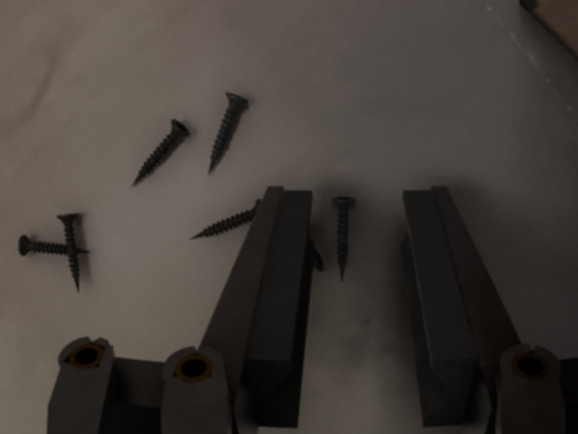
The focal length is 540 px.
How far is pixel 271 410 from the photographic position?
3.83 inches

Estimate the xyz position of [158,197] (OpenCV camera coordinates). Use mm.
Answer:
(-42, -6, 173)

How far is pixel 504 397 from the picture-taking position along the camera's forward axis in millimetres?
71

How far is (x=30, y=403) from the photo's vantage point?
7.36 inches

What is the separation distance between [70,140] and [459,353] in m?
0.14

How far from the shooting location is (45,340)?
0.601 feet

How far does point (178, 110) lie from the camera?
0.17 m

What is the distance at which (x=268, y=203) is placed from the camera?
13.5 cm

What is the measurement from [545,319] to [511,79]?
0.262 feet

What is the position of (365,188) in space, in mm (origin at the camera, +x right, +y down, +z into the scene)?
(23, -9, 165)

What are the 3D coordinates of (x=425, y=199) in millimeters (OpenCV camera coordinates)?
(34, -4, 134)

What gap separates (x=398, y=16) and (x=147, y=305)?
0.12 metres

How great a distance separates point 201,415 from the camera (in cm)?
7.3

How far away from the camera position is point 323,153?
165 millimetres

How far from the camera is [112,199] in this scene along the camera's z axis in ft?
0.57
